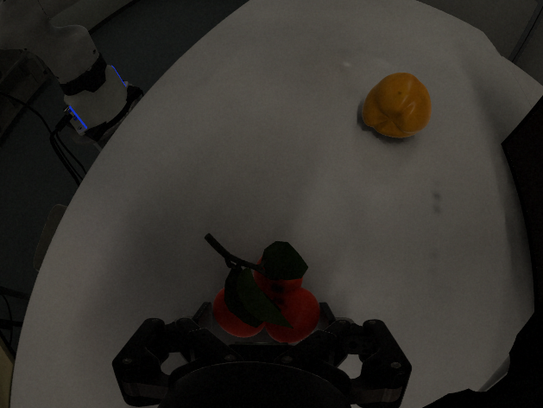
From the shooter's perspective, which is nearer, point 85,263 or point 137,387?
point 137,387

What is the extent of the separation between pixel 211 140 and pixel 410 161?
241 mm

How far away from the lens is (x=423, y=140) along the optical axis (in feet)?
0.912

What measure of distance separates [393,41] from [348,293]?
1.655ft

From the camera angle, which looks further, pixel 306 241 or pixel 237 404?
pixel 306 241

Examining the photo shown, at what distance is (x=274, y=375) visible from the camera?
60mm

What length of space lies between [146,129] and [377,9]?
66.8cm

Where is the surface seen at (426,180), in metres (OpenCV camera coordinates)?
(0.184, -0.028, 0.252)

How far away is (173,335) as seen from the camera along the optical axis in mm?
131

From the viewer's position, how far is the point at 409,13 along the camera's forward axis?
504 millimetres

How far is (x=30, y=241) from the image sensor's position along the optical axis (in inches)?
39.68

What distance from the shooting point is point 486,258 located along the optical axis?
20.7 cm

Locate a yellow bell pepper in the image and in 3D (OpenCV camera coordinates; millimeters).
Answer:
[394,112], at (134, -99, 233)

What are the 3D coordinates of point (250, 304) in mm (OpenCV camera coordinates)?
(-13, 61, 141)

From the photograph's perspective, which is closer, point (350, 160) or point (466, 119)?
point (350, 160)

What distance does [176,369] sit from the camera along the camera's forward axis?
0.300 feet

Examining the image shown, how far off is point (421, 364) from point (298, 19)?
24.20 inches

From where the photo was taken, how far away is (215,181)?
10.04 inches
